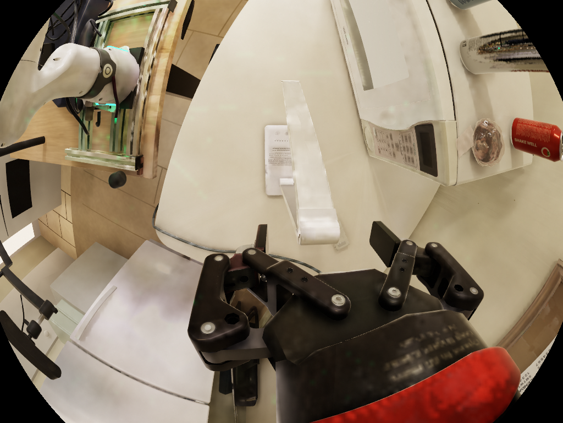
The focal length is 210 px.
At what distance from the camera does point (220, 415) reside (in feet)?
3.491

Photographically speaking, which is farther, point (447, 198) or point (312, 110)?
point (447, 198)

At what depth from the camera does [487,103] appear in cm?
18.5

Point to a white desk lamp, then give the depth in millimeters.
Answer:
(303, 181), 197 millimeters

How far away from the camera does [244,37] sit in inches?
15.34

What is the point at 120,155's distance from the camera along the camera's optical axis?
0.457 meters

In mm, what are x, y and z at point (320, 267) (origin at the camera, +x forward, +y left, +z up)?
(662, -130, -184)

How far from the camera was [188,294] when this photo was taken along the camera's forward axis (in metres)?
1.129

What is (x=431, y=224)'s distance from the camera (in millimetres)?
568

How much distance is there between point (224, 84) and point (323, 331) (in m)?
0.540

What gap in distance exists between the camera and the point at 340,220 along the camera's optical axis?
0.598 meters

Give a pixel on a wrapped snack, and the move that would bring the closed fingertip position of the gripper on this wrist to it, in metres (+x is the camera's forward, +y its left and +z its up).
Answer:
(492, 143), offset (0.000, -0.269, 0.109)

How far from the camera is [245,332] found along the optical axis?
0.068m

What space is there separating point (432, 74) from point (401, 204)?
477 millimetres

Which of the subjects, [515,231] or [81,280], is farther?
[81,280]

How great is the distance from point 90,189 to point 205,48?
1434mm

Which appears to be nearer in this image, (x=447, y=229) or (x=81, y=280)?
(x=447, y=229)

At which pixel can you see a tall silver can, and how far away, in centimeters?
(466, 65), 15.9 centimeters

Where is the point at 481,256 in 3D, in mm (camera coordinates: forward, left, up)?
(352, -519, -118)

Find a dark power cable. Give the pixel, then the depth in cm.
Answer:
(228, 251), 60.8 cm

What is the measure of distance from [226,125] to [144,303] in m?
1.039
